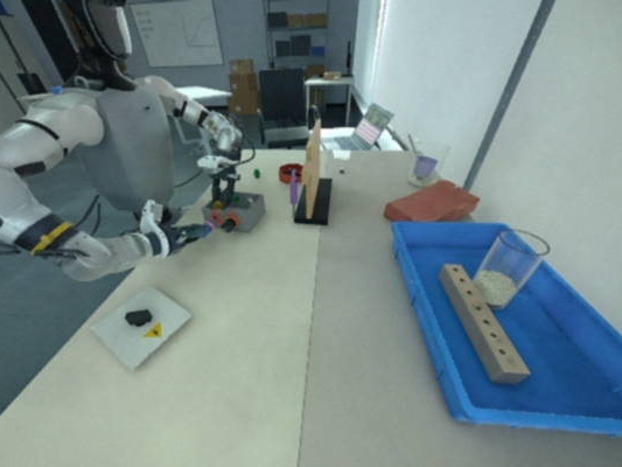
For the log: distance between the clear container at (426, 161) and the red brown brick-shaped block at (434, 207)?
Around 191 mm.

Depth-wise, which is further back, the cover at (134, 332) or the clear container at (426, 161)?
The clear container, I'd say.

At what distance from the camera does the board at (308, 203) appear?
Looks like 605 mm.

